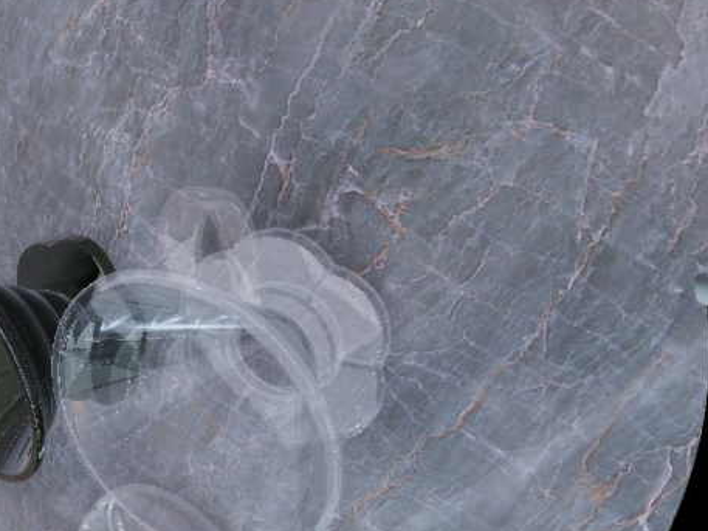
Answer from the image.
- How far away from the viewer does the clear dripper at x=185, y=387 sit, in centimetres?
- Approximately 19.4 centimetres
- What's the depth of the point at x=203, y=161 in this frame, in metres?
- Approximately 0.213 metres
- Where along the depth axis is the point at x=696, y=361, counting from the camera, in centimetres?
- Approximately 17.2 centimetres
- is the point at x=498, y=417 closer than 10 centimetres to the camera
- Nope
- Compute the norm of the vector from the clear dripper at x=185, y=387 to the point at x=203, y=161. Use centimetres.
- Approximately 9.4 centimetres
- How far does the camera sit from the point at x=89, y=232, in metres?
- Approximately 0.242 metres
